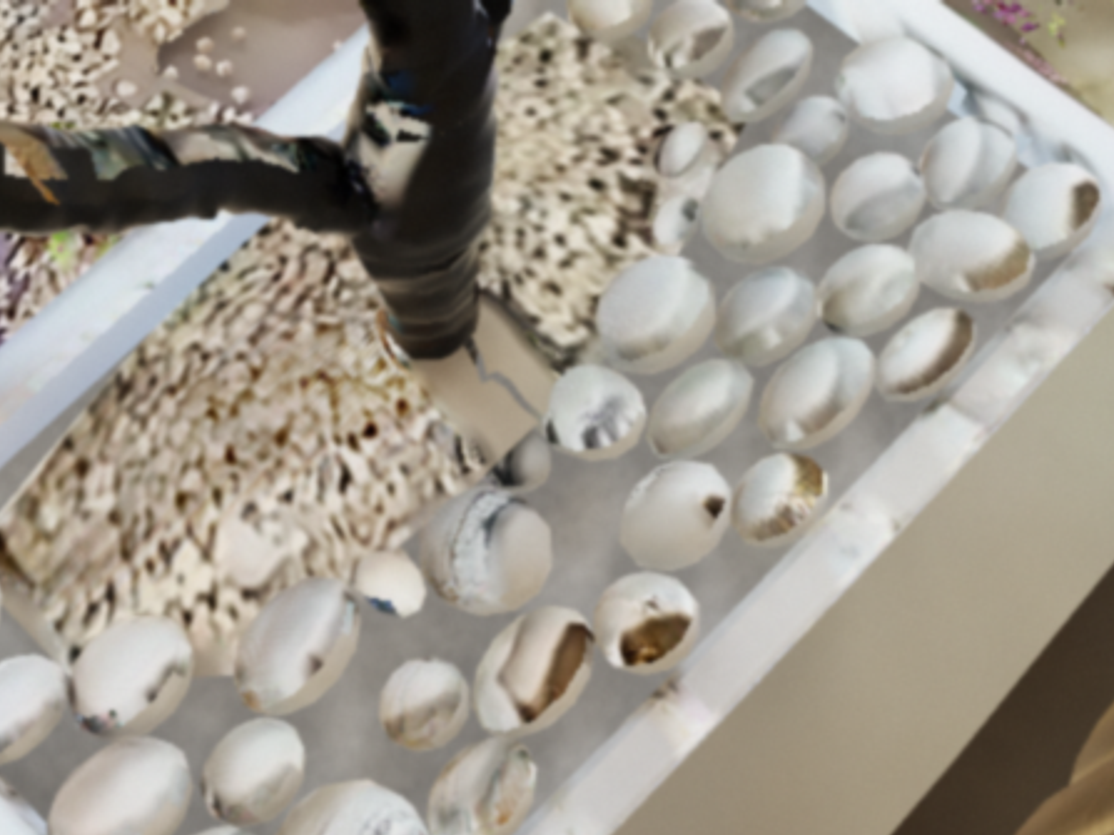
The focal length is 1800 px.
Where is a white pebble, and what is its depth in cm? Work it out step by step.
Location: (242, 793)
Opposite edges: (224, 822), (284, 722)
Apparent span = √((284 - 224)² + (822 - 722)²) = 117 px
True span ≈ 2.0 cm
Depth = focal length × true span / apparent span = 1800 × 2.0 / 117 = 30.8 cm
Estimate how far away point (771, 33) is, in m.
0.369
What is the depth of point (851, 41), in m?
0.379
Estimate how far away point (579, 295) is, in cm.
34.6
